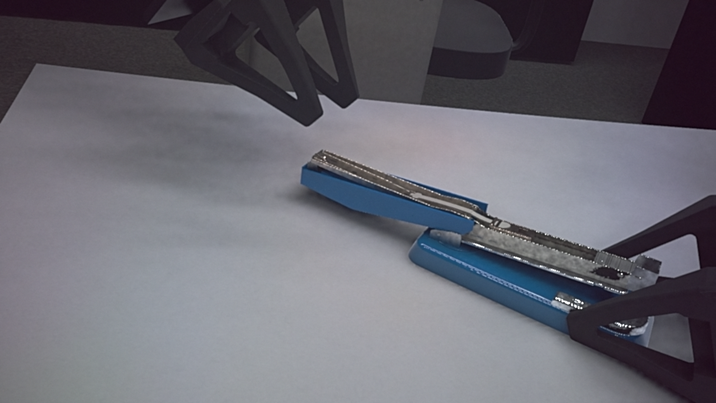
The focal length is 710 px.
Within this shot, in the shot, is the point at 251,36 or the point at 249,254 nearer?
the point at 249,254

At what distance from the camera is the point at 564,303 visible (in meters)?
0.370

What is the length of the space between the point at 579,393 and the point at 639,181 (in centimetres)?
27.0

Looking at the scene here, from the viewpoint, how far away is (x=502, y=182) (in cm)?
51.6

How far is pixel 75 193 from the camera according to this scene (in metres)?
0.409

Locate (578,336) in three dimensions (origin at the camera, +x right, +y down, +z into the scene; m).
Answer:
(0.114, 0.069, 0.365)

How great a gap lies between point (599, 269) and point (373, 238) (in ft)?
0.422

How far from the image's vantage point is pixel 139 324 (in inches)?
12.83

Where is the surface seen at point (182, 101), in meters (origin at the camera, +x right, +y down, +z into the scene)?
(-0.134, -0.076, 0.542)

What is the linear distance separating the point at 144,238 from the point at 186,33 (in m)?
0.114

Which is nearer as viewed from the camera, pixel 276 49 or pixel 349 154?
pixel 276 49

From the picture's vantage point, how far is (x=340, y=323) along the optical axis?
1.152ft

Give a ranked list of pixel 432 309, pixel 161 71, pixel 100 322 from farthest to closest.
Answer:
pixel 161 71
pixel 432 309
pixel 100 322

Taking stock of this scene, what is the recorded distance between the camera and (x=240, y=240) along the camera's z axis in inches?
15.65

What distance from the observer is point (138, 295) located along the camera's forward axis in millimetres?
343

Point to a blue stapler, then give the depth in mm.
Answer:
(494, 265), 395 mm

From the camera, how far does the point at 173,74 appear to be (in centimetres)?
223.8

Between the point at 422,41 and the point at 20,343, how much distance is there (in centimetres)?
51.3
